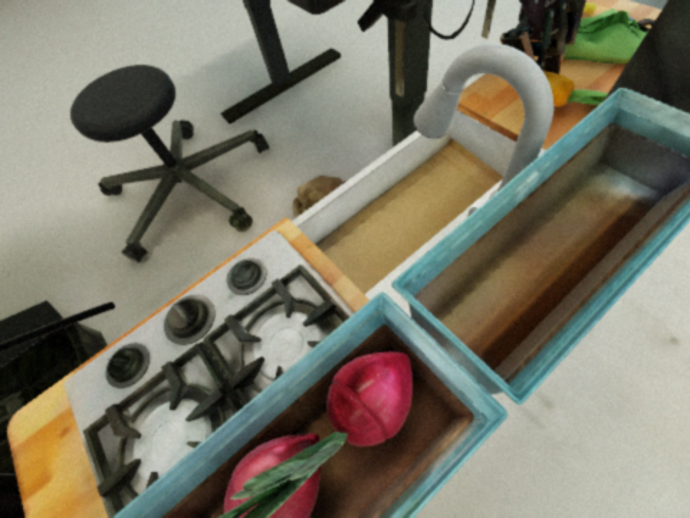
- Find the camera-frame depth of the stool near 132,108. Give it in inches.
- 37.4 in.
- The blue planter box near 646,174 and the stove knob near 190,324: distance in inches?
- 18.3 in.
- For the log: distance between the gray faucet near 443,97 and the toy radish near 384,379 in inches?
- 9.7 in.
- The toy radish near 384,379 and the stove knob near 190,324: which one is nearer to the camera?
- The toy radish.
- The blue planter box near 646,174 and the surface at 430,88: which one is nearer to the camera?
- The blue planter box near 646,174.
